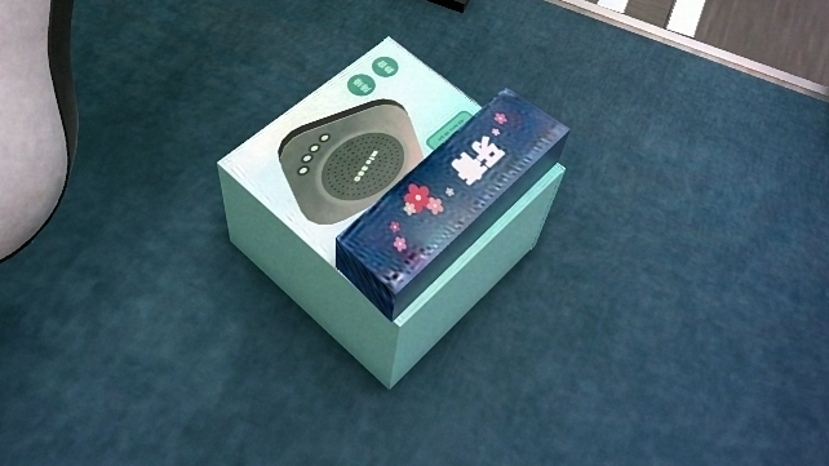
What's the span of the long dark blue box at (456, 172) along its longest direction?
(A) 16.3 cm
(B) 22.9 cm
(A) 16.3 cm
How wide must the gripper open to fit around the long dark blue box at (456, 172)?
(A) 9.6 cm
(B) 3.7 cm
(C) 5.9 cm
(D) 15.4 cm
(C) 5.9 cm
